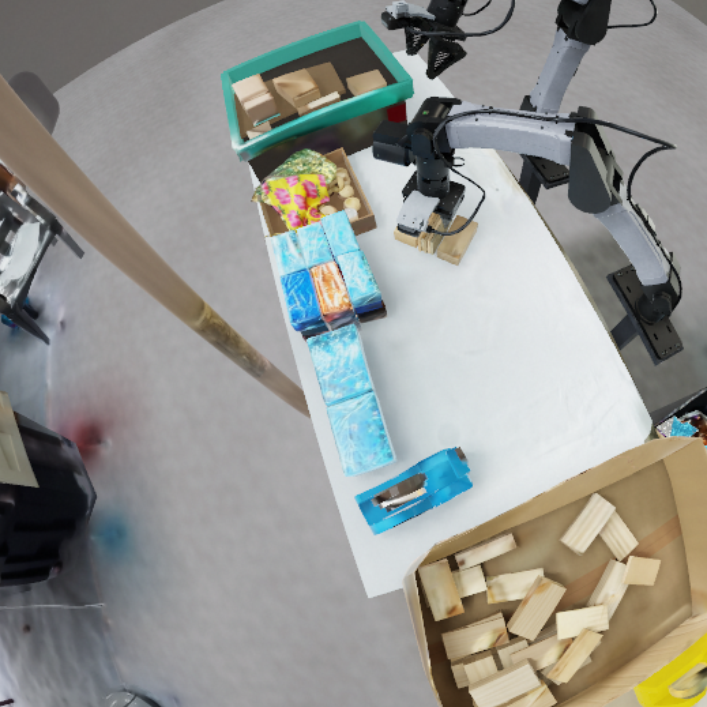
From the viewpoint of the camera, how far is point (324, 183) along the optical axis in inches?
34.17

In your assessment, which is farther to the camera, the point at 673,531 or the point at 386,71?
the point at 386,71

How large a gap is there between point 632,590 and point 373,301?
2.301 feet

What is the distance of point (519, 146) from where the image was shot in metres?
0.487

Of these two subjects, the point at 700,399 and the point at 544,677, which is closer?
the point at 544,677

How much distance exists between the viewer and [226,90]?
860 millimetres

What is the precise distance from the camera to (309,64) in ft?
3.014

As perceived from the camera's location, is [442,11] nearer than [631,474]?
Yes

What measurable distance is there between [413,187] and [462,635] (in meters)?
0.763

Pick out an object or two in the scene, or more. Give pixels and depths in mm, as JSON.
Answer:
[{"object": "blue tape dispenser", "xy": [432, 480], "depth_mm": 635}, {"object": "wooden block", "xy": [601, 510], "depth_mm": 565}, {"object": "light blue wrapped block", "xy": [315, 247], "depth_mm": 750}, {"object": "thin wooden board", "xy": [541, 658], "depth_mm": 480}]

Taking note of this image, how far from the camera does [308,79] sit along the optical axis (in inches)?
31.45

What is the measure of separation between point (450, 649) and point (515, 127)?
76.6cm

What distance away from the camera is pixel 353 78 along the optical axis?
0.807 metres

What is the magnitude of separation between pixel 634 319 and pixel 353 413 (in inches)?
22.62

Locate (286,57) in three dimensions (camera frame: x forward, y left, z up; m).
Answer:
(0.921, 0.188, 0.798)

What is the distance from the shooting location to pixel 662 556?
1.739 feet

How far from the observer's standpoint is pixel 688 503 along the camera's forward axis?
0.519 metres

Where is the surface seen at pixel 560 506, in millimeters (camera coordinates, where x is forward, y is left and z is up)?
(598, -338, -256)
